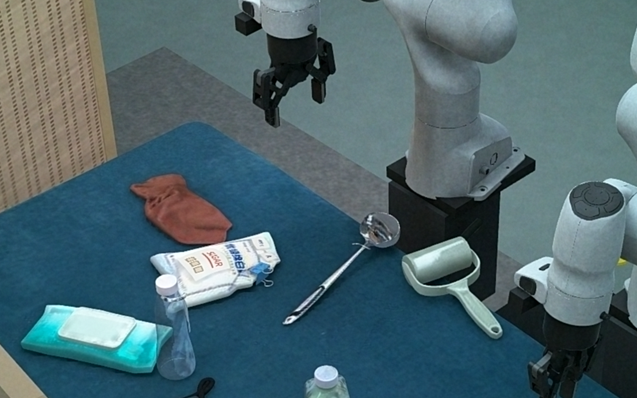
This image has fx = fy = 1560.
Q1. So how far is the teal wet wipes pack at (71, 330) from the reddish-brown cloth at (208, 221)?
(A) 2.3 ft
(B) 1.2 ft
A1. (B)

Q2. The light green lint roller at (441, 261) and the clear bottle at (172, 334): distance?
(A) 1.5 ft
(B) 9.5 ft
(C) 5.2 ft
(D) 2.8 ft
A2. (A)

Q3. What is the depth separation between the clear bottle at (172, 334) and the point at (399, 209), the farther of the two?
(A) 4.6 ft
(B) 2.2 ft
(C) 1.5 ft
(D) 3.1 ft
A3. (C)

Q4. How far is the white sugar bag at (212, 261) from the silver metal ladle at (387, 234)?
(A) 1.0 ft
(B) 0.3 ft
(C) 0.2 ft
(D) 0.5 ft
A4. (A)

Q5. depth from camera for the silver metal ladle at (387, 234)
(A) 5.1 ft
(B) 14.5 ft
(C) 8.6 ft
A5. (C)

